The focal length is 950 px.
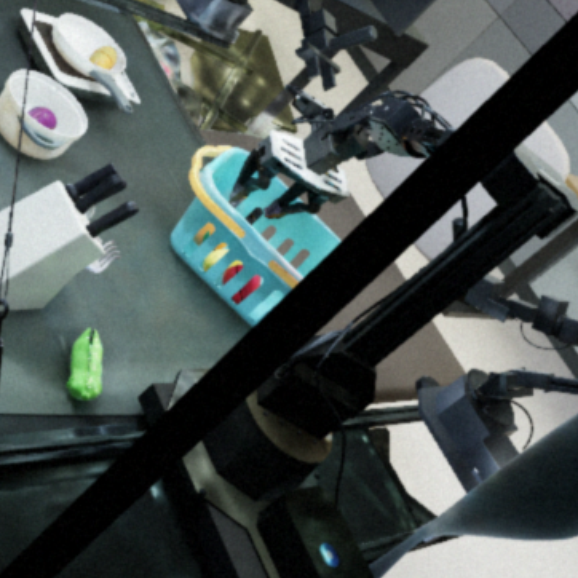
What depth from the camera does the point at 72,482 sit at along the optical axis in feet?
3.02

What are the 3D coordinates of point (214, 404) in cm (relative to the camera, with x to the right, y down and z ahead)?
(-4.1, 6.3, 52.5)

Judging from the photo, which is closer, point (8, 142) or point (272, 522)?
point (272, 522)

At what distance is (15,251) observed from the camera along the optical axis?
95.0 centimetres

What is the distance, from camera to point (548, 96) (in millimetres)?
422

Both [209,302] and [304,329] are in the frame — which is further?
[209,302]

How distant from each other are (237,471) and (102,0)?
0.98 metres

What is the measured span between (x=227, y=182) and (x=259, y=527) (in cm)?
54.4

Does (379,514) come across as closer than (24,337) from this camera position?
No

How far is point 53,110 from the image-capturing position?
1258mm

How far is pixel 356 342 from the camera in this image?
0.95 m

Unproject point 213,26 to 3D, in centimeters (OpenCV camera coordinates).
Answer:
(-15.0, -51.9, 184.5)

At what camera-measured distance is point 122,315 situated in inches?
44.43

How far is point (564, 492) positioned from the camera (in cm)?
92.0

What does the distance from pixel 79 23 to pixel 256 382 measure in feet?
3.36

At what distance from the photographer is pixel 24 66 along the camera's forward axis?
4.340ft

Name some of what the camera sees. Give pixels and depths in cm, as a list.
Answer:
- white pan (80,40): 140.3 cm

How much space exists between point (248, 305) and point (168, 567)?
42.4 centimetres
